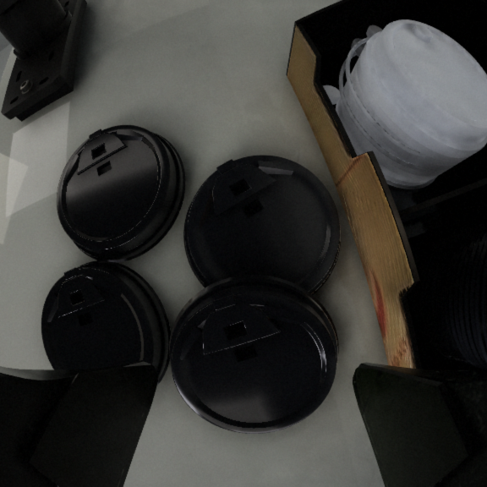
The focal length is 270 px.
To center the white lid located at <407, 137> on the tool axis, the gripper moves 0.08 m to the right and 0.09 m up.
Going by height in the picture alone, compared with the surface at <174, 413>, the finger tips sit higher.
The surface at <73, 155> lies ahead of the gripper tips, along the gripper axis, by 0.08 m.
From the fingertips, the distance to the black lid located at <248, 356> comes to 0.02 m.
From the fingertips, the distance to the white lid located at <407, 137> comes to 0.13 m.
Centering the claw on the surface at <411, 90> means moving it 0.07 m to the right and 0.11 m up.
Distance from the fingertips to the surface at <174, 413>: 0.08 m.
